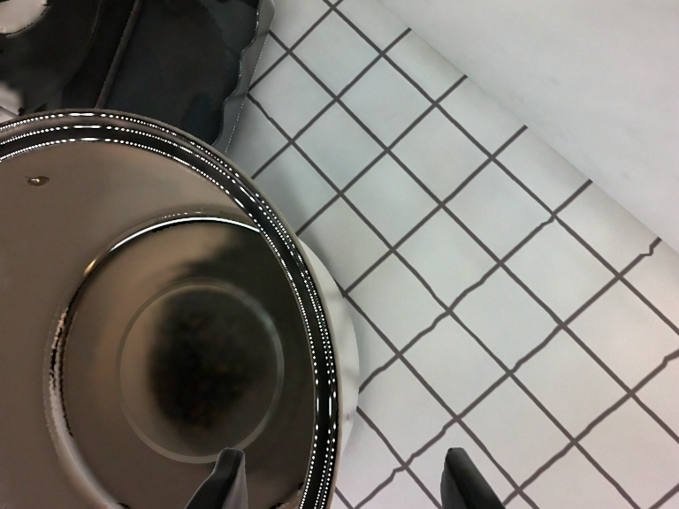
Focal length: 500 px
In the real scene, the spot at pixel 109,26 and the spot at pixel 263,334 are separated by twenty-four centimetres, point to point.
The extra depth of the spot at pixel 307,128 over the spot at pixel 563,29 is twelve centimetres.
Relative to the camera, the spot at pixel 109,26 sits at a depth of thirty-five centimetres.
